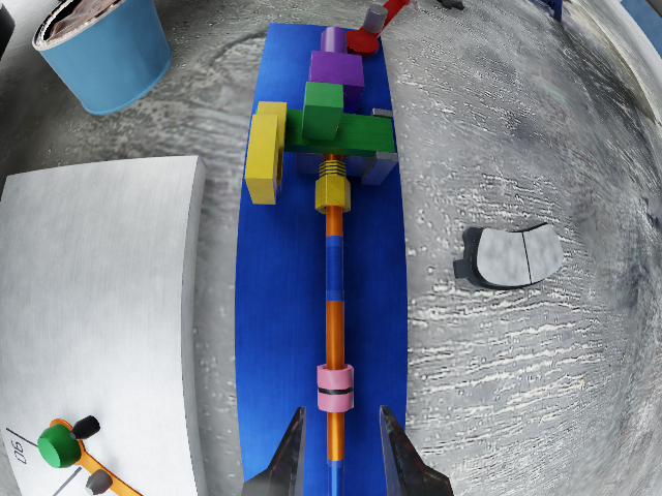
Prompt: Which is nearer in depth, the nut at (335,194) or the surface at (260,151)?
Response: the surface at (260,151)

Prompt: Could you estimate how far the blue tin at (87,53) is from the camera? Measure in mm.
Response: 111 millimetres

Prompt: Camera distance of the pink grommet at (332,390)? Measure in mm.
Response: 115 millimetres

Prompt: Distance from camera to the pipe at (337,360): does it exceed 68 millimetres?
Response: yes

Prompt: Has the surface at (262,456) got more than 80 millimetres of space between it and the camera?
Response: yes

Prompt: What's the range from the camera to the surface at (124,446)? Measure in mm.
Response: 114 millimetres

